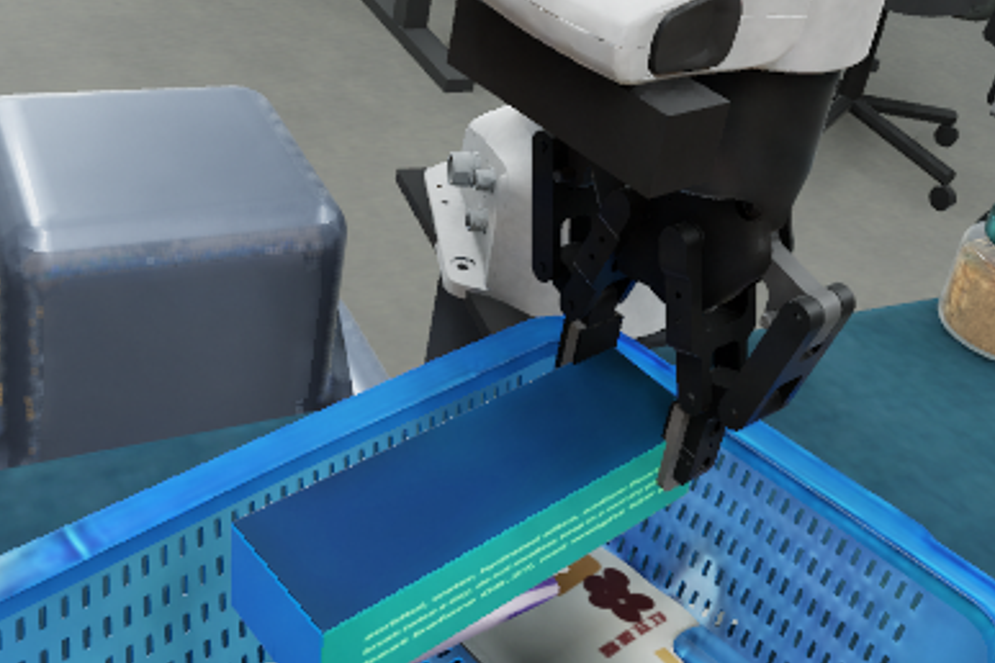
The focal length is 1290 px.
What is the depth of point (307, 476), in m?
0.512
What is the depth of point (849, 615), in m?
0.545
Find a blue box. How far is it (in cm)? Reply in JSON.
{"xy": [384, 535], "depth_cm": 39.9}
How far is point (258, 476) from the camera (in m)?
0.492
